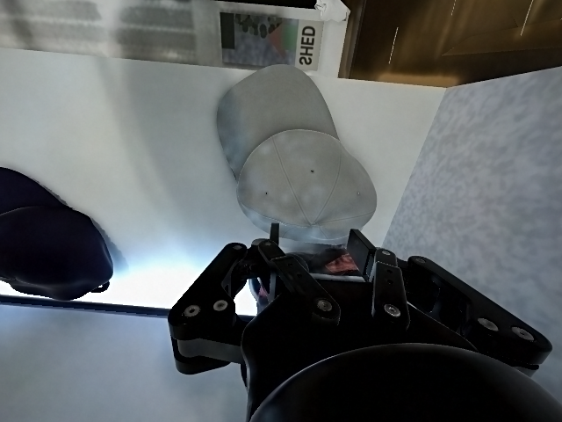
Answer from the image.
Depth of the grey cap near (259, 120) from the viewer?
approx. 23.4cm
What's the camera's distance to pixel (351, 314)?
approx. 7.3cm
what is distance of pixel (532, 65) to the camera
approx. 30.2cm
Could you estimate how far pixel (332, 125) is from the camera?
approx. 25.2cm
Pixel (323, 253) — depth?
approx. 32.8cm
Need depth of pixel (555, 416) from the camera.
approx. 2.7cm
